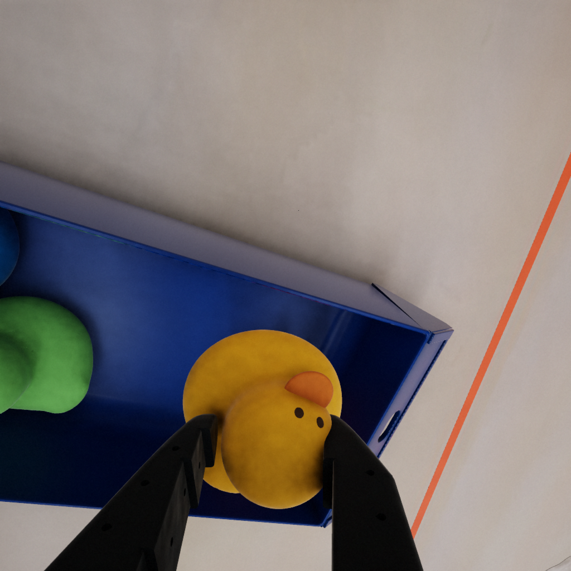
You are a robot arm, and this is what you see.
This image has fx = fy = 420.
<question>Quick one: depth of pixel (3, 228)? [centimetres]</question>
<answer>Its depth is about 13.6 cm.</answer>
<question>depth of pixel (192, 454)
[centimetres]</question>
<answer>That's 8.6 cm.</answer>
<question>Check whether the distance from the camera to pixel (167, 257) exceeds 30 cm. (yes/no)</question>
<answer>No.</answer>
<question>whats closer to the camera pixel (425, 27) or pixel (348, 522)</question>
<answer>Pixel (348, 522) is nearer the lens.</answer>
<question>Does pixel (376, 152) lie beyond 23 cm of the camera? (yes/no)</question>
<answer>No.</answer>
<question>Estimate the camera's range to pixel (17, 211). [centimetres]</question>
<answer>Its depth is about 10.6 cm.</answer>
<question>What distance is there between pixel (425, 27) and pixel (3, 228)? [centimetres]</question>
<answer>Roughly 16.6 cm in a straight line.</answer>
